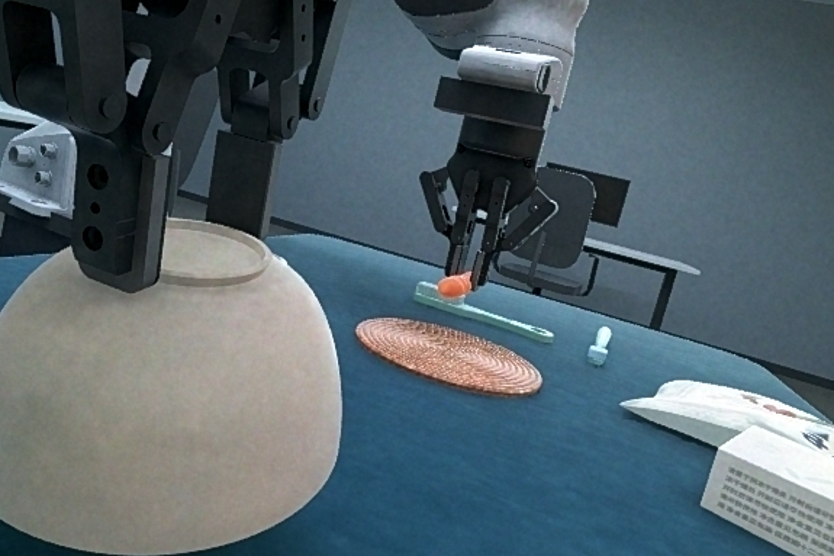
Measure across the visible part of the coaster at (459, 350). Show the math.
Actual size: about 15.5 cm
Edges: (355, 330), (540, 383)
Size in pixels = sqrt((540 - 355)^2 + (383 - 330)^2) = 192 px
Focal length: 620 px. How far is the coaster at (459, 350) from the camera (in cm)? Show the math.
Depth = focal length * actual size / size in pixels = 620 * 15.5 / 192 = 50.1 cm
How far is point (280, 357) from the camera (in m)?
0.174
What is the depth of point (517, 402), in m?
0.458
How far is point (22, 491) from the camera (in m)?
0.155
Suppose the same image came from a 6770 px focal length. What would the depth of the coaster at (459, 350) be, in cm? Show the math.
Depth = focal length * actual size / size in pixels = 6770 * 15.5 / 192 = 546.5 cm
